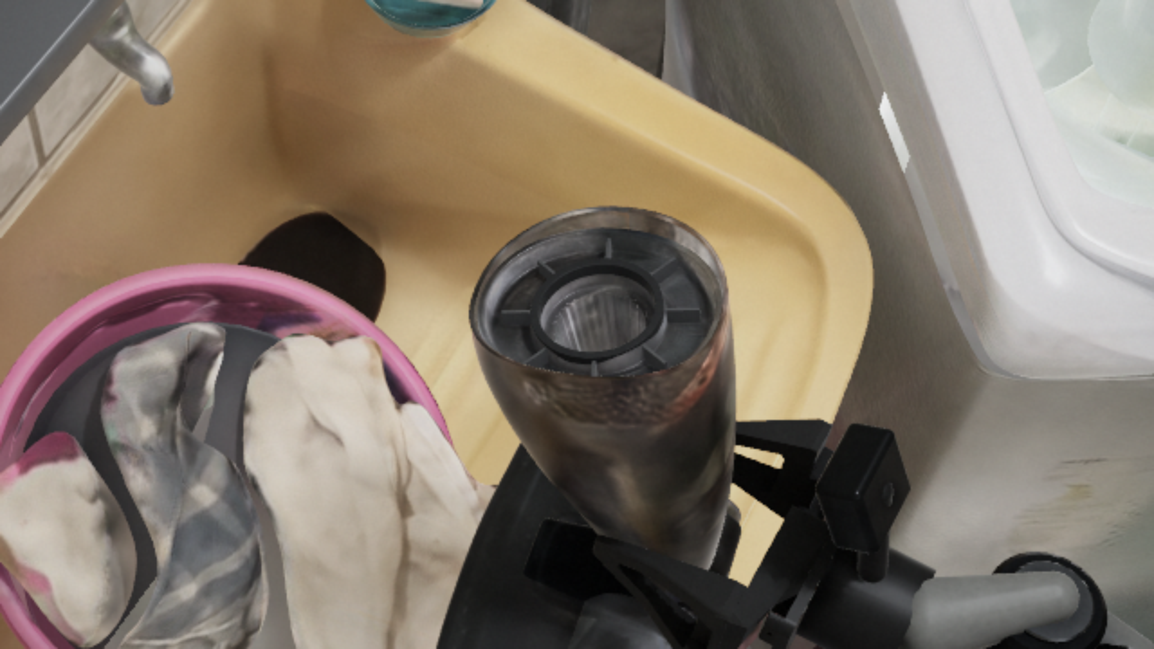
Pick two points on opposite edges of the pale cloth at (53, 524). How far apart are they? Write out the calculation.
Actual size: about 10.1 cm
Edges: (12, 461), (118, 621)
Apparent size = sqrt((118 - 12)^2 + (621 - 461)^2) = 192 px
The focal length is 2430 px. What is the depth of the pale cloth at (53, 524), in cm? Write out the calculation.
Depth = focal length * actual size / apparent size = 2430 * 10.1 / 192 = 127.8 cm
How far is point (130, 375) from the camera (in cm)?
130.0
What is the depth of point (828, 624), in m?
1.119
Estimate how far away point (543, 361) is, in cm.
105.9
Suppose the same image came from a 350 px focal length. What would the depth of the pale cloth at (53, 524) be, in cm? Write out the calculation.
Depth = focal length * actual size / apparent size = 350 * 10.1 / 192 = 18.4 cm
